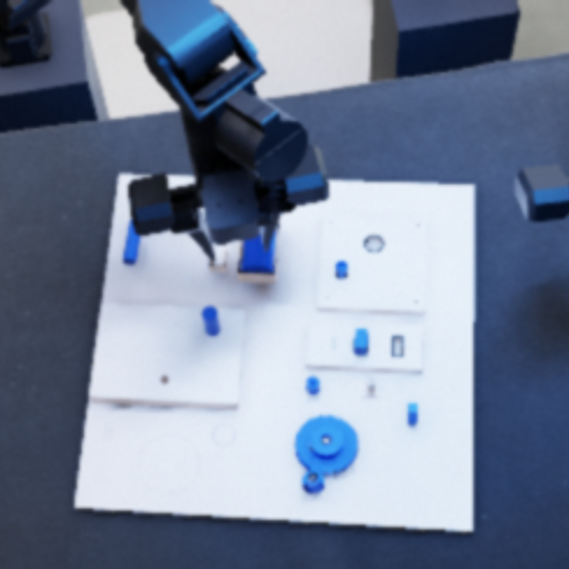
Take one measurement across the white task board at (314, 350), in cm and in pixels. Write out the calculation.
Actual size ≈ 38.1 cm
Endpoints: (95, 338), (472, 359)
Size in pixels = sqrt((472 - 95)^2 + (359 - 338)^2) = 378 px
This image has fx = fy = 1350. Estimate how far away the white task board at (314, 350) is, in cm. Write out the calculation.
Depth = focal length * actual size / size in pixels = 1350 * 38.1 / 378 = 136.1 cm
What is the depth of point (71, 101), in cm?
158.2
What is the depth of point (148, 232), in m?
1.27
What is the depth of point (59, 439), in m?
1.36
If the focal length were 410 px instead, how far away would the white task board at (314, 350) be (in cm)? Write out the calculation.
Depth = focal length * actual size / size in pixels = 410 * 38.1 / 378 = 41.3 cm
